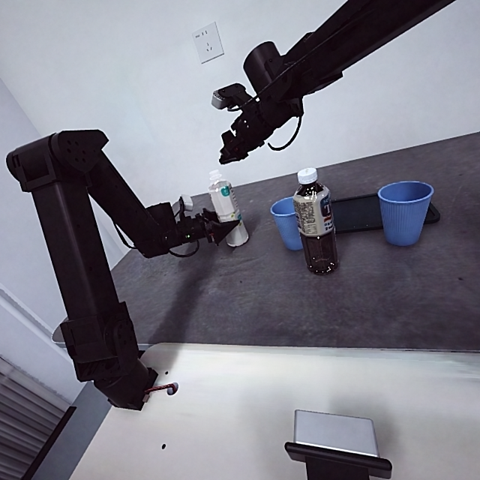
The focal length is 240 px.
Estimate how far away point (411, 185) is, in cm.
45.4
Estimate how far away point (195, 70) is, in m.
0.85
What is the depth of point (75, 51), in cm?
89.9
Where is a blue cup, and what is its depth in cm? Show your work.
Position in the image: (397, 217)
Endpoints: (405, 181), (405, 245)
Size in pixels = 245 - 181 = 64 px
Actual size ~ 12.5 cm
Distance from the camera = focal length * actual size / size in pixels = 240 * 12.5 / 64 = 46.9 cm
